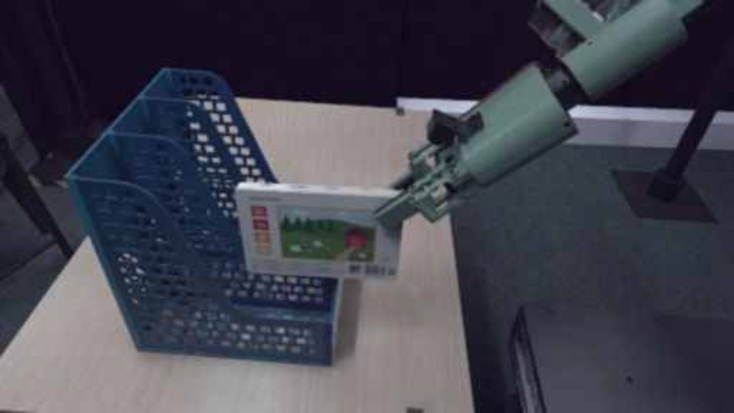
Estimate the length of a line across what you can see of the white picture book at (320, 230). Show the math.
Actual size ≈ 17.9 cm
Edge pixels: (239, 226), (401, 235)
Size in pixels = √((401 - 239)² + (235 - 226)²) = 162 px
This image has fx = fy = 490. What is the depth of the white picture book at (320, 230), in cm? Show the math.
Depth = focal length · actual size / size in pixels = 490 · 17.9 / 162 = 54.1 cm
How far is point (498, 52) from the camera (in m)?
2.221
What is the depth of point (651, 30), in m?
0.383
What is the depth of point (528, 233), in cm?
183.5
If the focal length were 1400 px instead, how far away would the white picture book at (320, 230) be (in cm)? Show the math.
Depth = focal length · actual size / size in pixels = 1400 · 17.9 / 162 = 154.7 cm
